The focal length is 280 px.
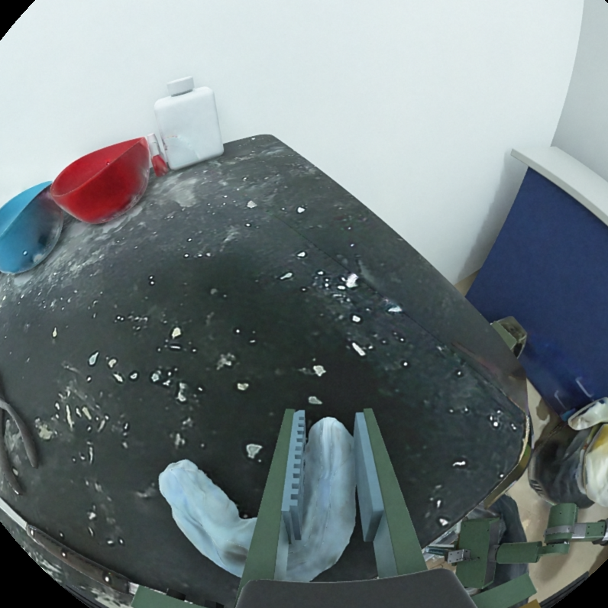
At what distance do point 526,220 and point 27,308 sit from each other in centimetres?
128.1

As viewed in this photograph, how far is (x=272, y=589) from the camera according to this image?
18 millimetres

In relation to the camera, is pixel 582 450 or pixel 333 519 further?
pixel 582 450

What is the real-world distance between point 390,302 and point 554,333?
114.4 cm

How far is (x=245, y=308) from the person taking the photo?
17.6 centimetres

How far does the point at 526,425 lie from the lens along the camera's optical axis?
113 mm

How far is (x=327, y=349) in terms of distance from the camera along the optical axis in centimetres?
15.6

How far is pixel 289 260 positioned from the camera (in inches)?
7.89

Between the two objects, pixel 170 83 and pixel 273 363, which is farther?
pixel 170 83

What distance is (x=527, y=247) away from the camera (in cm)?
79.4

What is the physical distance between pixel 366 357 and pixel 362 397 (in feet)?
0.080

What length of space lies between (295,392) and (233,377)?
36mm

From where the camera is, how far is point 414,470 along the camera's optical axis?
111mm

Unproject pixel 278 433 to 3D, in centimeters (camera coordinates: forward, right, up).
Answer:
(12.8, -1.3, -6.5)

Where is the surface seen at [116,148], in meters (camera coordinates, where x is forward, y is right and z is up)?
(0.266, -0.255, 0.198)

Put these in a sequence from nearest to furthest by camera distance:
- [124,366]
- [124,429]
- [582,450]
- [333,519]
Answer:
[333,519]
[124,429]
[124,366]
[582,450]

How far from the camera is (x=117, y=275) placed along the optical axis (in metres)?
0.201
